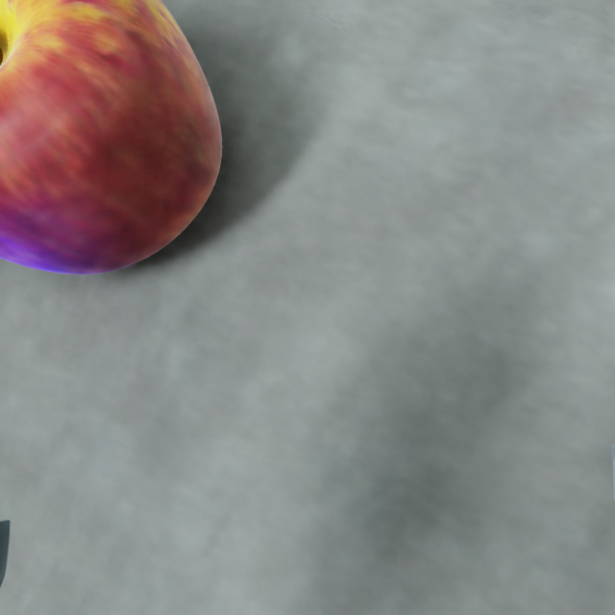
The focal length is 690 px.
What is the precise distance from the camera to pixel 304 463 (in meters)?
0.161

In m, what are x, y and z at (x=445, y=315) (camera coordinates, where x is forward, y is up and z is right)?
(0.165, -0.002, 0.033)

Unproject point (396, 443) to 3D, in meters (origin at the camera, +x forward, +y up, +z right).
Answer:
(0.159, -0.031, 0.021)

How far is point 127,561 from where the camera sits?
161 millimetres

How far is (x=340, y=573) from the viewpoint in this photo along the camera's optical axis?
0.501 feet

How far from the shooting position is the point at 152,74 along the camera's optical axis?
134 millimetres

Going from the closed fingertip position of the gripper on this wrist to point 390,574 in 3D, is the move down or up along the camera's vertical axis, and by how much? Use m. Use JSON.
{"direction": "down", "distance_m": 0.031}

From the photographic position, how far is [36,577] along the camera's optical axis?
0.538ft

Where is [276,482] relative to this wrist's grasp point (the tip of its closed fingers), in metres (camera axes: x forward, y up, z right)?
(0.069, -0.014, -0.007)

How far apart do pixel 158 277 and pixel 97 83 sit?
6.5 cm

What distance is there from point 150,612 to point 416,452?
71 millimetres

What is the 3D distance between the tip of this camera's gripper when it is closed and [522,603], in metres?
0.078

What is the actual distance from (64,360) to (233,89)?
0.088 m

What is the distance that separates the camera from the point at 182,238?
183mm

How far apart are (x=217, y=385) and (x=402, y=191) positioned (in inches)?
2.68

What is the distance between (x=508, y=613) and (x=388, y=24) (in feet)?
0.499

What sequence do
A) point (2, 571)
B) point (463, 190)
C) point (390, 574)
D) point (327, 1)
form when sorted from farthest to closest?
point (327, 1)
point (463, 190)
point (390, 574)
point (2, 571)

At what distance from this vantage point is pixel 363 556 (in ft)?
0.502

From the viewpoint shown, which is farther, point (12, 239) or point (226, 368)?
point (226, 368)

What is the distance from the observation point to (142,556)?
161mm

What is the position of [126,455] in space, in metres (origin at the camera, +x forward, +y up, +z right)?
(0.169, -0.036, -0.044)

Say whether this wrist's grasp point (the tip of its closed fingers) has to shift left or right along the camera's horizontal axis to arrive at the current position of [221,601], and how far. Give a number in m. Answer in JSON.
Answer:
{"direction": "left", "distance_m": 0.019}

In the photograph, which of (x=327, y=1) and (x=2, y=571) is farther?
(x=327, y=1)

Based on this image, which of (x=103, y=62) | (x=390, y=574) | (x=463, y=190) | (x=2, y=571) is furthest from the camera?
(x=463, y=190)

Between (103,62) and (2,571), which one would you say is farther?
(103,62)

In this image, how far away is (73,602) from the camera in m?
0.161

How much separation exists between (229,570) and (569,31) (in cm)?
16.1
